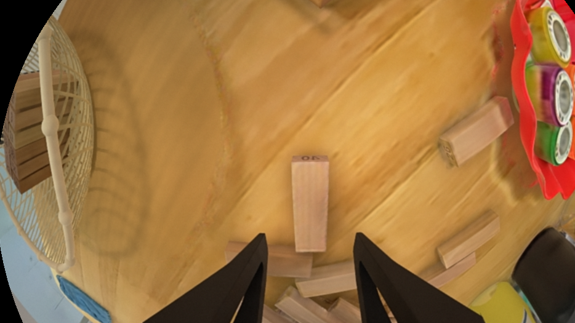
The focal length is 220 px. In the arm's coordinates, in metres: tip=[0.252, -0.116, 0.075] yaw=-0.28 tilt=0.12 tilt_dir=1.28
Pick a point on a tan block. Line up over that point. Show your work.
Tan block: pixel (308, 180)
Where the gripper would land: (310, 214)
Gap right in the picture ≈ -0.002 m
Gap up in the picture ≈ 0.023 m
Picture right, in the arm's axes = (cos(yaw), sin(yaw)) = (cos(-0.28), sin(-0.28)) = (0.961, -0.276)
Picture up, in the arm's axes = (-sin(yaw), cos(yaw)) = (0.276, 0.961)
Move = gap right * picture right + gap up * picture up = -0.002 * (0.961, -0.276) + 0.023 * (0.276, 0.961) = (0.004, 0.023) m
New position = tip + move = (0.252, -0.116) + (0.004, 0.023) = (0.256, -0.093) m
Distance to move = sqrt(0.004^2 + 0.023^2) = 0.023 m
Lined up before moving (within 0.02 m)? 0.023 >= 0.02, so no
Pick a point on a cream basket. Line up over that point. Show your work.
Cream basket: pixel (80, 153)
Where the gripper would land: (310, 214)
Gap right in the picture ≈ -0.151 m
Gap up in the picture ≈ 0.059 m
Picture right, in the arm's axes = (cos(yaw), sin(yaw)) = (cos(-0.28), sin(-0.28)) = (0.961, -0.276)
Picture up, in the arm's axes = (-sin(yaw), cos(yaw)) = (0.276, 0.961)
Move = gap right * picture right + gap up * picture up = -0.151 * (0.961, -0.276) + 0.059 * (0.276, 0.961) = (-0.129, 0.098) m
New position = tip + move = (0.252, -0.116) + (-0.129, 0.098) = (0.123, -0.018) m
Distance to move = sqrt((-0.129)^2 + 0.098^2) = 0.162 m
Lined up before moving (within 0.02 m)? 0.162 >= 0.02, so no
